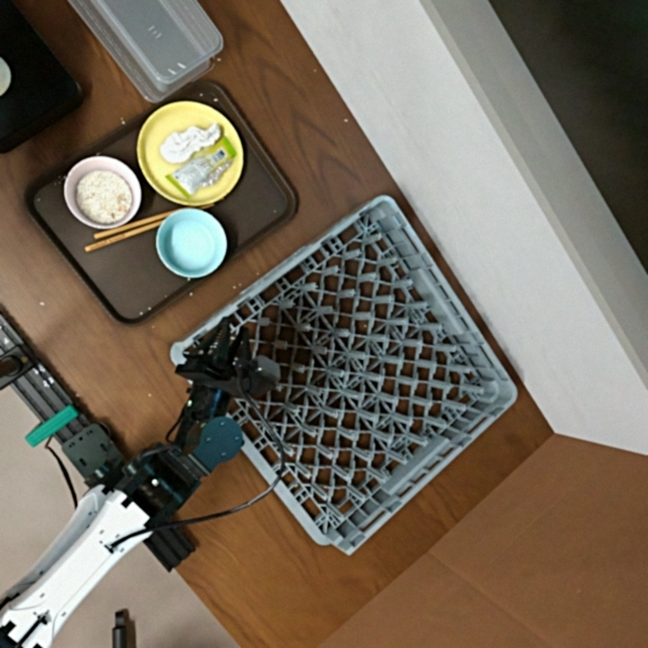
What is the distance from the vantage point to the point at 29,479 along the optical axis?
1682 mm

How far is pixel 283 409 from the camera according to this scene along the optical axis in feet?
3.71

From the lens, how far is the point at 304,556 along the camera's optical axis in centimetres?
114.7

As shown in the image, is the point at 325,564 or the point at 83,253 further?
the point at 325,564

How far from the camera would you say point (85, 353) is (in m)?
1.02

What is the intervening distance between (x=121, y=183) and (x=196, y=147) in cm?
14.6

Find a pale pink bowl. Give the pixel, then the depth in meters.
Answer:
[102, 162], 0.992 meters

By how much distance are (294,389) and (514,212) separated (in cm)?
51.4

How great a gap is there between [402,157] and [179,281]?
48.3cm

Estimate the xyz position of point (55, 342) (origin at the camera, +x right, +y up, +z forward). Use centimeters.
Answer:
(-46.2, -3.1, 100.7)

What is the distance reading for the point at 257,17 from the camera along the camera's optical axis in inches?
43.72

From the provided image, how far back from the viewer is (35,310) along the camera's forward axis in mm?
997

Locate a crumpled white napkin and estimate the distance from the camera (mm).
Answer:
(176, 153), 1039 mm

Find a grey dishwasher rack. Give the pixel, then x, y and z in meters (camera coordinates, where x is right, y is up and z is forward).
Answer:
(391, 232), at (0.136, 0.183, 1.173)

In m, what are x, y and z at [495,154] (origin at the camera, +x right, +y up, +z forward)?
(0.265, 0.261, 0.904)

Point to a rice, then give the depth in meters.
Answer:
[96,200], 1.006 meters

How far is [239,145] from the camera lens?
1075mm

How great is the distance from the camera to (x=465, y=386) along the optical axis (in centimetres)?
122.0

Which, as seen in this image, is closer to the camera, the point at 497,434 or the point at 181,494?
the point at 181,494

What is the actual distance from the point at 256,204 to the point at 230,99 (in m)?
0.20

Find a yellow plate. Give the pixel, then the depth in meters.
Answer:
(150,134), 1.043 meters

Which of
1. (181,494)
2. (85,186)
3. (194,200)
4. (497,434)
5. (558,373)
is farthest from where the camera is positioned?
(497,434)

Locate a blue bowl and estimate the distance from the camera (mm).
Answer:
(196,255), 1071 mm
